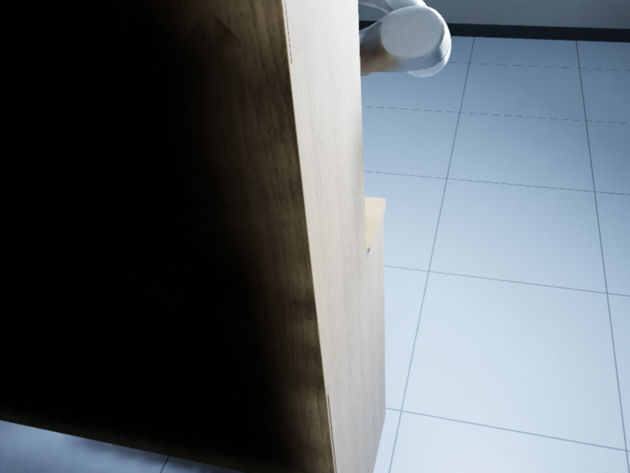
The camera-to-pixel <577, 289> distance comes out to 206 centimeters.
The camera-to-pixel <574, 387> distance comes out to 176 centimeters.
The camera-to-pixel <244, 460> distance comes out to 112 centimeters.
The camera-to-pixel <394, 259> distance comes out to 225 centimeters.
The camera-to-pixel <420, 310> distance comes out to 205 centimeters.
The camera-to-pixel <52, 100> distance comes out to 71 centimeters.
